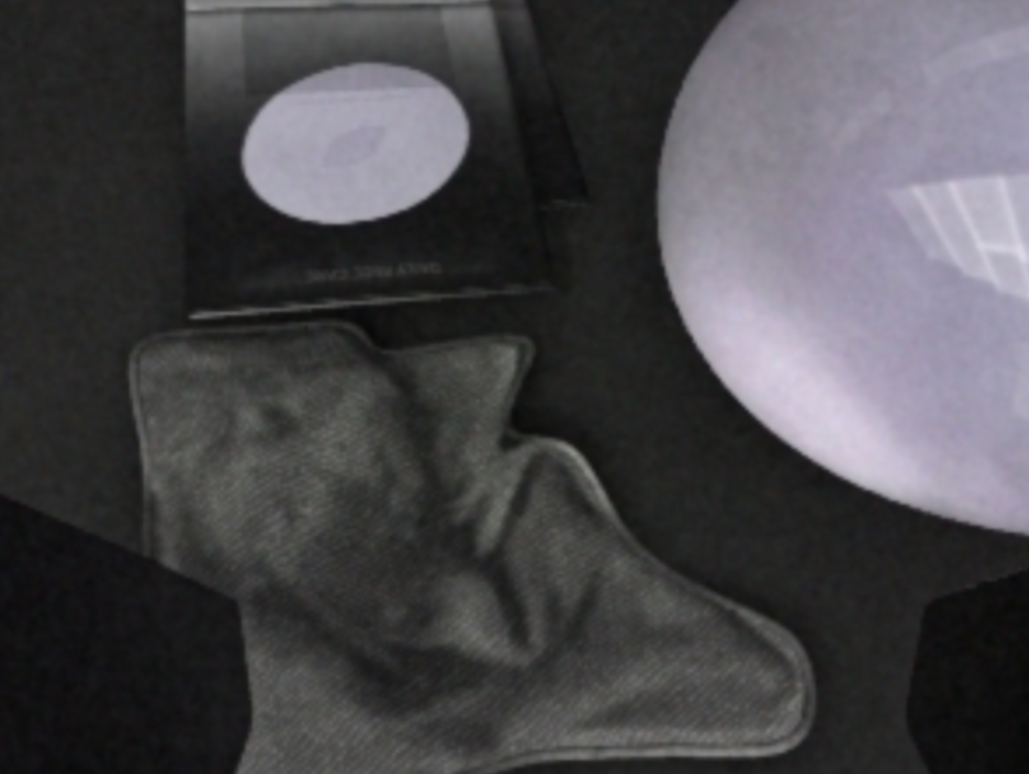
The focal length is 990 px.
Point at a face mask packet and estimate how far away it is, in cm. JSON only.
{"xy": [323, 110], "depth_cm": 37.9}
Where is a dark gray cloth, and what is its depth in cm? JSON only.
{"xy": [355, 590], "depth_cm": 28.4}
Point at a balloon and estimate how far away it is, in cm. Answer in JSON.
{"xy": [981, 159], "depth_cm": 21.5}
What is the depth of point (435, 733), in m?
0.256
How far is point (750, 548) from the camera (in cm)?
31.5
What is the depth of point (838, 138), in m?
0.230
